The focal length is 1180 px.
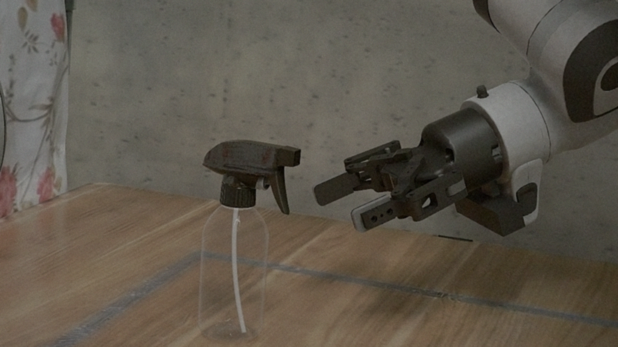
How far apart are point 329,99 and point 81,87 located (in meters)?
0.35

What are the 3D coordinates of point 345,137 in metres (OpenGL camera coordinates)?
(0.046, 0.046, -1.478)

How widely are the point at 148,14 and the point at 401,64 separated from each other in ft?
1.13

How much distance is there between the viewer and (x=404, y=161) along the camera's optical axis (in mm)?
1110

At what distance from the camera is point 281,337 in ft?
3.52

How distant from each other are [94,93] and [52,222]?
259 mm

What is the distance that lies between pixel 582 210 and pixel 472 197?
0.981 ft

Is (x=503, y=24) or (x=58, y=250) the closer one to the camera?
(x=503, y=24)

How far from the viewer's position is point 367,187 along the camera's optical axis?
1.14 m

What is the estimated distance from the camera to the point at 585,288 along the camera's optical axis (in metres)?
1.28

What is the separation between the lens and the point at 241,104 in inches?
59.70

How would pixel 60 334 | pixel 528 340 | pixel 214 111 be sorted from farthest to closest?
pixel 214 111, pixel 528 340, pixel 60 334

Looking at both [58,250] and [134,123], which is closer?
[58,250]

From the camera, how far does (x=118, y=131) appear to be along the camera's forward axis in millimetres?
1582

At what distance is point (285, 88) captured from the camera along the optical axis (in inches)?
58.76

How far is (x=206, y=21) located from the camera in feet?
4.96

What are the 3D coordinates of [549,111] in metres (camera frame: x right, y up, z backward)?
(0.225, 0.058, -1.100)

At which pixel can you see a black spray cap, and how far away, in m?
(239, 168), 1.024 m

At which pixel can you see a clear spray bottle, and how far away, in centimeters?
(222, 251), 102.6 centimeters
